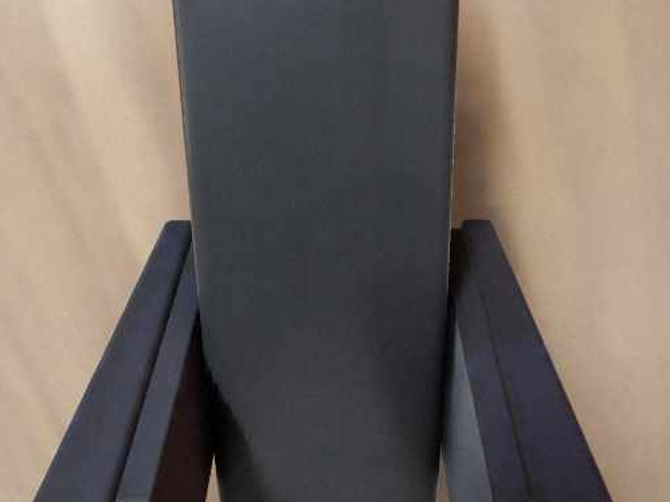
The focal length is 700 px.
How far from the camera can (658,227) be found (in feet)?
0.421

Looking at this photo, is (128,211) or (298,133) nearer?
(298,133)

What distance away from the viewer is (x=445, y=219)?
0.069m

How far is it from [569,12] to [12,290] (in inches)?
4.45

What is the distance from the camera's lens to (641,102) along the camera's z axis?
11.9cm

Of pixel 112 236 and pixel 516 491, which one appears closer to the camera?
pixel 516 491

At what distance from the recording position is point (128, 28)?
11.5cm

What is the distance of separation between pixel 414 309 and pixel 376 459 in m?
0.021

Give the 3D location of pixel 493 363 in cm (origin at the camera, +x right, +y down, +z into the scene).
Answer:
(1.6, 1.1, 7.3)

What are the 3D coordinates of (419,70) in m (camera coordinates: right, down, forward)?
(0.008, -0.016, 0.062)

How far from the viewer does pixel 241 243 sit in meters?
0.069

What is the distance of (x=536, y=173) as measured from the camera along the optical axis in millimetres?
124

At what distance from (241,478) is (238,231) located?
0.033m

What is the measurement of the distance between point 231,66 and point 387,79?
0.55 inches

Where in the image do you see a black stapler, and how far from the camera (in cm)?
[265, 14], 5.9 cm

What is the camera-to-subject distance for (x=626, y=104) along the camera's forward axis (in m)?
0.119

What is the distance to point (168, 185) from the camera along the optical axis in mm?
126
